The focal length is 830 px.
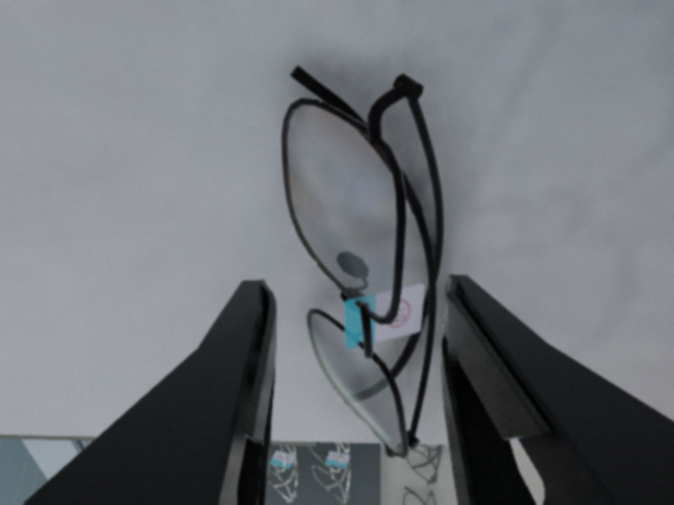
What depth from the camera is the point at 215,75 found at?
0.546 ft

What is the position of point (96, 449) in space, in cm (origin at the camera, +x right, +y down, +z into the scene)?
(-2.7, 2.2, 9.4)

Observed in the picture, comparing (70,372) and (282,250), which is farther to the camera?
(70,372)

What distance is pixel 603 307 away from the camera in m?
0.22

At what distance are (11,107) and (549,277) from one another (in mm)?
133

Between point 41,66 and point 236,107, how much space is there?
0.04m

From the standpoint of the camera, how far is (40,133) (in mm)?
180

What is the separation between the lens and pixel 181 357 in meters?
0.24

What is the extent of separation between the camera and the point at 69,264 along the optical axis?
8.42 inches

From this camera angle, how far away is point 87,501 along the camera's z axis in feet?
0.28

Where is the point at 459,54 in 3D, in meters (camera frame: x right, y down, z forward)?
(0.023, -0.038, 0.161)

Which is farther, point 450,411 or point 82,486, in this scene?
point 450,411

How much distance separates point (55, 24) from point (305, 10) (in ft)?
0.16

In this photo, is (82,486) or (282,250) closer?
(82,486)

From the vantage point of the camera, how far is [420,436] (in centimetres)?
27.6

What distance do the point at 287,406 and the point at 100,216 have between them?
0.10m

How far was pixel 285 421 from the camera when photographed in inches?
10.69
